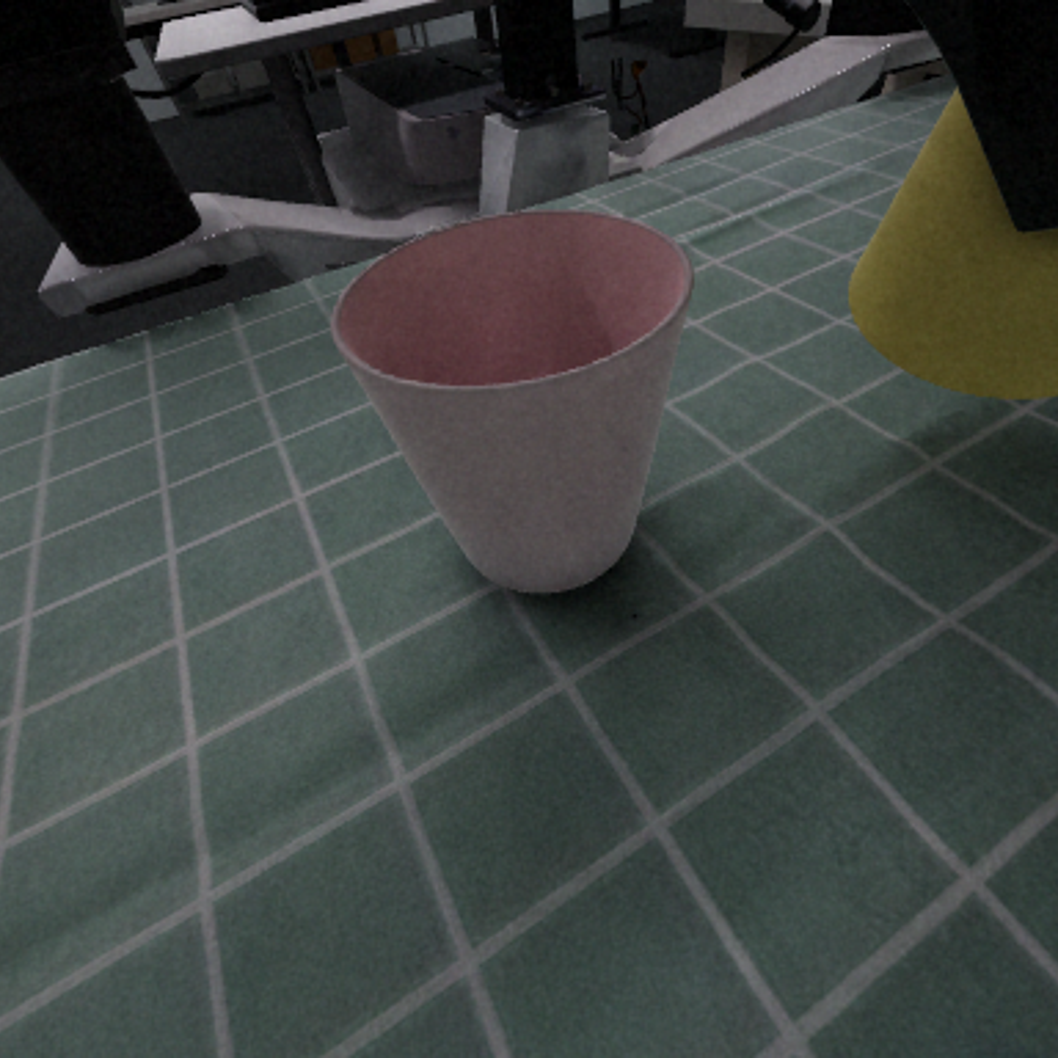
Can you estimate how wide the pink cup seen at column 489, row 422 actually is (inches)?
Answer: About 2.6 in
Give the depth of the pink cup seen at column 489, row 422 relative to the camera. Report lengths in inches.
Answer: About 3.7 in
